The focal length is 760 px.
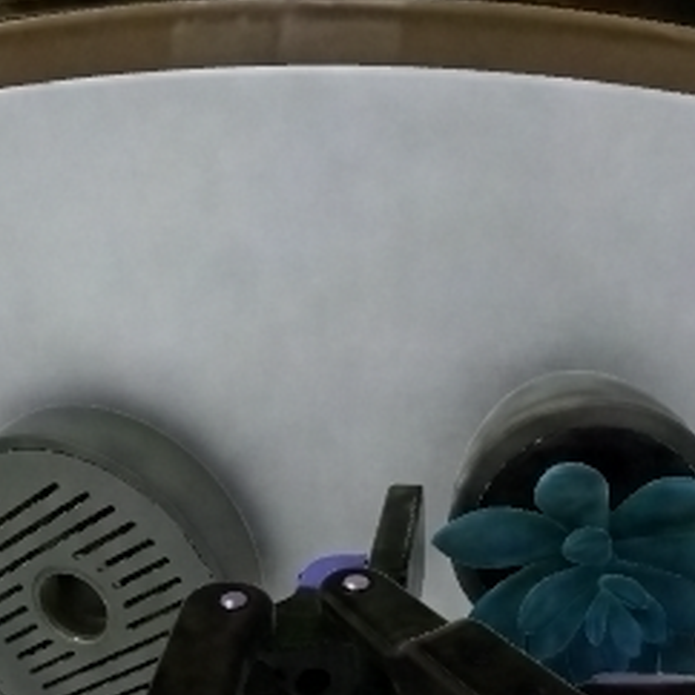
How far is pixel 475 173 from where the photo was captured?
183mm

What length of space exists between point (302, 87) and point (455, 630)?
141mm

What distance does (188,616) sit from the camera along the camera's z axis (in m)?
0.105

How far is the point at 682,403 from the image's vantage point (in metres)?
0.188

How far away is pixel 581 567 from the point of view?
13.4 cm

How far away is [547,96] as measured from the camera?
0.175 meters

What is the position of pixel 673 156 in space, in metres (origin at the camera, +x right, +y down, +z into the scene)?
(0.078, -0.050, 0.173)

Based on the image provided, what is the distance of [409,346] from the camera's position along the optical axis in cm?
19.7

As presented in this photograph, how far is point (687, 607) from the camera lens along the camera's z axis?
0.421 feet

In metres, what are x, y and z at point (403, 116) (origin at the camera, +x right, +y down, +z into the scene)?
(0.012, -0.057, 0.183)

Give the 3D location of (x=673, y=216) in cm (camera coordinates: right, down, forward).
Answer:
(8.0, -3.5, 17.7)

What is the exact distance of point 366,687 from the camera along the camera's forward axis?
110mm

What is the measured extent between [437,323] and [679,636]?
9.8 cm

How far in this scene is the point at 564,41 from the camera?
0.204 meters

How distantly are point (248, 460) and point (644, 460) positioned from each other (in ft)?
0.372
